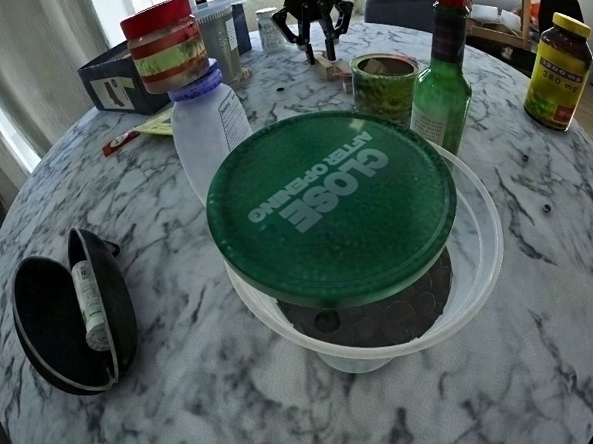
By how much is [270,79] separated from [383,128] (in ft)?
1.357

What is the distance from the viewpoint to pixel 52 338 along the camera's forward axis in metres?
0.180

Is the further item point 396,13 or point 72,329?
point 396,13

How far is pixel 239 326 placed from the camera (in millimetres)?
201

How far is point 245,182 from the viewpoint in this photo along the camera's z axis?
0.102 m

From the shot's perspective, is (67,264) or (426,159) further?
(67,264)

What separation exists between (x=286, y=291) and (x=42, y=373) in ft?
0.665

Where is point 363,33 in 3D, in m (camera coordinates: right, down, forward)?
(0.158, -0.447, 0.586)

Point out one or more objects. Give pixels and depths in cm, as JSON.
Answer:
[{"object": "red packet", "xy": [110, 149], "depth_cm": 40.1}, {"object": "green hot sauce bottle", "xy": [454, 93], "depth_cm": 18.0}, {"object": "green lid", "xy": [269, 208], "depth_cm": 9.2}, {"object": "wooden block", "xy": [325, 68], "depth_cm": 40.8}, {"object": "yellow supplement jar", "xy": [549, 79], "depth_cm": 24.7}, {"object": "black case", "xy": [56, 338], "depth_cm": 18.4}]

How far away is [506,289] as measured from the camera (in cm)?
18.1

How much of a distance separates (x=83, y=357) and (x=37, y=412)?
94 mm

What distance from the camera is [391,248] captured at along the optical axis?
0.077 meters

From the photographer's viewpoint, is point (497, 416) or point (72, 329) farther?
point (72, 329)

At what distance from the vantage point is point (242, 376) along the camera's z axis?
177mm

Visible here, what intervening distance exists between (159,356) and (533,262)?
310 mm

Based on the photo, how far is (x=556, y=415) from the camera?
11.2 centimetres

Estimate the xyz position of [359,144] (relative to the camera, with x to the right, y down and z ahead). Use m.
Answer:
(0.024, -0.029, 0.106)

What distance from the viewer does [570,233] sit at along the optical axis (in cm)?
19.5
